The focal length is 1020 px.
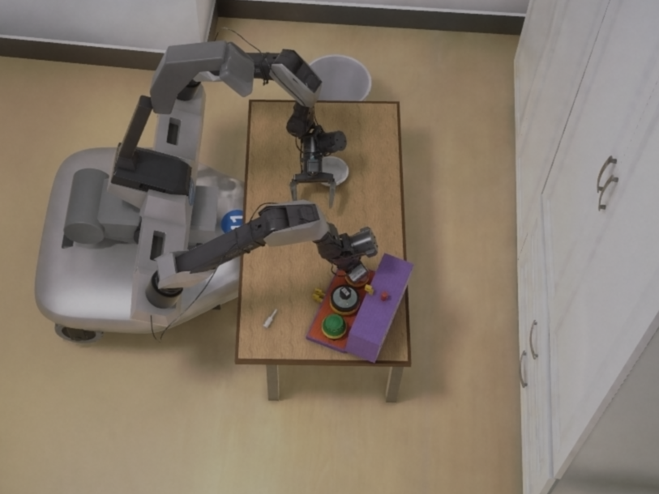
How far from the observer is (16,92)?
3.489 meters

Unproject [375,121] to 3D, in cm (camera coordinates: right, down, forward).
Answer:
(13.9, -37.7, 308.7)

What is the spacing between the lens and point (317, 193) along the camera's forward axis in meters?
2.945

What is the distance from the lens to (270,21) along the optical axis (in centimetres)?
369.0

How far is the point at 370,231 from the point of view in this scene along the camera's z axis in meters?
2.549

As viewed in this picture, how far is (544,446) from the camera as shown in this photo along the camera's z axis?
244.2 cm

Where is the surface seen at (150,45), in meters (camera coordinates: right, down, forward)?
(-0.610, -0.685, 3.464)

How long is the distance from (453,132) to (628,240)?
161.1 centimetres

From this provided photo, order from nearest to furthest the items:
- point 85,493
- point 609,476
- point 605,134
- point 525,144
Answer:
1. point 605,134
2. point 609,476
3. point 85,493
4. point 525,144

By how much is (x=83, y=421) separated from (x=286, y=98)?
1306 mm

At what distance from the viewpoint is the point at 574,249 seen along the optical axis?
7.779ft

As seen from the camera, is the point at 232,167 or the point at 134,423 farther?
the point at 232,167

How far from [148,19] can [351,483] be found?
5.376 ft

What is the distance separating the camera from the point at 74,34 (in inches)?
135.97

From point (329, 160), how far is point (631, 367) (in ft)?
4.419

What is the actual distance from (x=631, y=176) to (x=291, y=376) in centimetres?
133.8

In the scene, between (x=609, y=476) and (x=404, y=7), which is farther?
(x=404, y=7)

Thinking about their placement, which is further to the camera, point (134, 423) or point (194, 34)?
point (194, 34)

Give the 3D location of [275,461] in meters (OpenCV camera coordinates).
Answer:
(-0.150, 0.591, 2.826)

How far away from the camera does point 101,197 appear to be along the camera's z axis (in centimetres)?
281.0

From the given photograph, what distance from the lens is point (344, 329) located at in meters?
2.661

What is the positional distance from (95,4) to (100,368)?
1.209 meters

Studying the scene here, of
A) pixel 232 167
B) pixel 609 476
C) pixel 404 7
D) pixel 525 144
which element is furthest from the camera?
pixel 404 7
